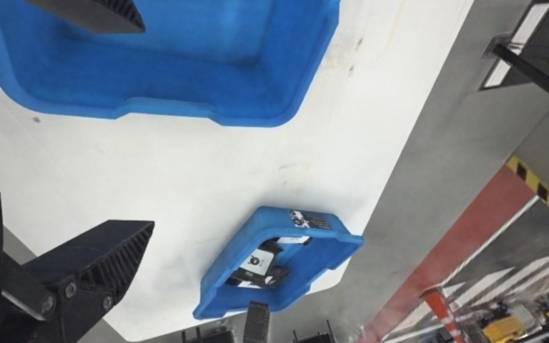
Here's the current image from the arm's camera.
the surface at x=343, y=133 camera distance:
0.493 m
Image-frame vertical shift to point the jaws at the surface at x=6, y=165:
down
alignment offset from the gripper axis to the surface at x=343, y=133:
right 0.152 m and down 0.009 m
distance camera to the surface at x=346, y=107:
0.454 m
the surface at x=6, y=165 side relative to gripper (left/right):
left
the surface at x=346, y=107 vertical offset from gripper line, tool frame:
up 0.028 m
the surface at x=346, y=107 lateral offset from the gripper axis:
right 0.150 m
